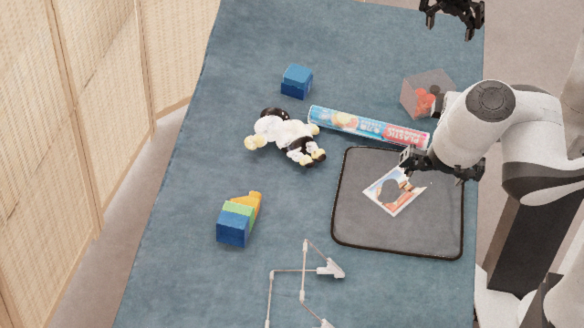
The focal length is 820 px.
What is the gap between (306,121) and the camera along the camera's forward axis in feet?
6.611

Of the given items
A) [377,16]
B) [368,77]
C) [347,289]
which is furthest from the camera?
[377,16]

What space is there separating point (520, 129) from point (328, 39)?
1.065 meters

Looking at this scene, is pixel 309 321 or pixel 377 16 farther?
pixel 377 16

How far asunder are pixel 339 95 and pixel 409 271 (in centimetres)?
55.4

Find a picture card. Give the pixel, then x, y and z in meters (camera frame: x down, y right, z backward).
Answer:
[397, 173], at (0.022, 0.245, -1.905)

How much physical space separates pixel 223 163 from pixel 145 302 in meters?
0.407

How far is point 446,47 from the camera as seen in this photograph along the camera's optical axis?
7.335 ft

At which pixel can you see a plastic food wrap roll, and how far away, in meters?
(351,121), 1.963 meters

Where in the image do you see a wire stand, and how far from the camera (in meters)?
(328,269), 1.678 meters

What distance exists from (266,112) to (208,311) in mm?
525

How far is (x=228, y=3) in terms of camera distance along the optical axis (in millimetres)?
2322

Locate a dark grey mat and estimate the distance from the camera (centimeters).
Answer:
(365, 226), 179.5 centimeters

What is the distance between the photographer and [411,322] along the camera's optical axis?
1.644 metres

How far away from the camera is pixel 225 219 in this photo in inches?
67.62

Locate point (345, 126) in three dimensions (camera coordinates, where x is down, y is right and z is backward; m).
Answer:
(-0.091, 0.128, -1.967)

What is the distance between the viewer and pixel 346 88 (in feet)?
6.900

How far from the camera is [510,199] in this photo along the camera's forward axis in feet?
7.357

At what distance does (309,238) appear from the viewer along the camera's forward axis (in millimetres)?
1773

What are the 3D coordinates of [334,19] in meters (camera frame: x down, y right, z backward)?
(-0.405, 0.119, -2.295)

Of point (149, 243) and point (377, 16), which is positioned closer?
point (149, 243)

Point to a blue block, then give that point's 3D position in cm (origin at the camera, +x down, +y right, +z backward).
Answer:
(301,86), at (-19.3, 2.4, -203.4)
